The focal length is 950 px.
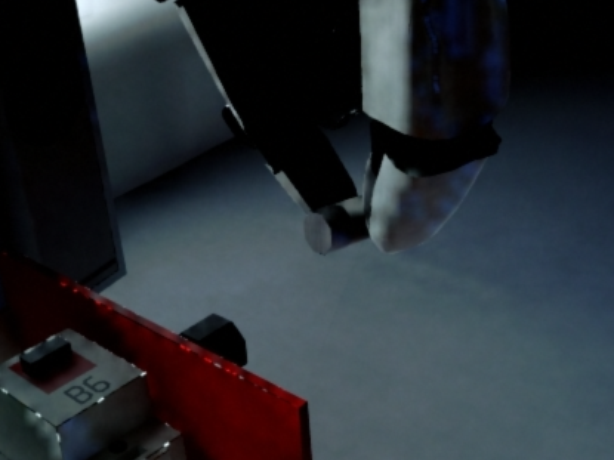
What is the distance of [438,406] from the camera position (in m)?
0.414

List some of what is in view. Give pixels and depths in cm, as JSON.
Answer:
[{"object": "fuse", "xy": [336, 227], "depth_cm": 30.1}]

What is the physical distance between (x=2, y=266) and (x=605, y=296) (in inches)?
11.61

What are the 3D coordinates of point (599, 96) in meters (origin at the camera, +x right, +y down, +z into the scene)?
(0.223, -0.101, 0.731)

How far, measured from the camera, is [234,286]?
1.686ft

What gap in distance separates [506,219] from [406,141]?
314mm

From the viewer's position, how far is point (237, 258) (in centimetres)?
54.2

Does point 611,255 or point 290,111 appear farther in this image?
point 611,255

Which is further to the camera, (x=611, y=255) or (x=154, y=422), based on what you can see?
(x=611, y=255)

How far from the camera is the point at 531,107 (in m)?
0.721

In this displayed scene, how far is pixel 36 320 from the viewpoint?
14.48 inches

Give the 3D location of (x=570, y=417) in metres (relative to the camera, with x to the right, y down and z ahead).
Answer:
(0.111, 0.079, 0.403)

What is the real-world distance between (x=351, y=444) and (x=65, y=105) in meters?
0.202

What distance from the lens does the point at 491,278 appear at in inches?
19.90

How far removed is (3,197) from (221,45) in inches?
6.51

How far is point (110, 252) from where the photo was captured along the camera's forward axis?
0.467 meters

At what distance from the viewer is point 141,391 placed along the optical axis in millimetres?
310

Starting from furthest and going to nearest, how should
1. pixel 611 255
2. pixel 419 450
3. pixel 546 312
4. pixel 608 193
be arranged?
pixel 608 193 → pixel 611 255 → pixel 546 312 → pixel 419 450
